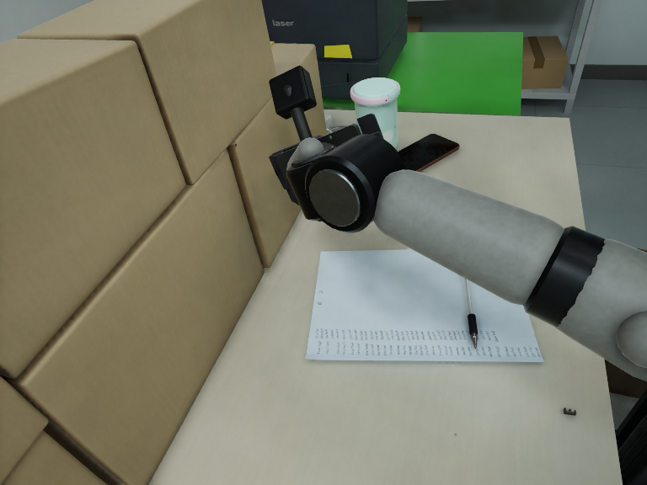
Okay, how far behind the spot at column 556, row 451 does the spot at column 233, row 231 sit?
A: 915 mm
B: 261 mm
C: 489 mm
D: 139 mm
D
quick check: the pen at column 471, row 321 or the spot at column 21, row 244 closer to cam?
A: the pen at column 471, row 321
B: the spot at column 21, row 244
B
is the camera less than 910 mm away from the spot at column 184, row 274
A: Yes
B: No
A
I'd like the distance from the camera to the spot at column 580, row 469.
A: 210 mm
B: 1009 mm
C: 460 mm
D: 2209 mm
C
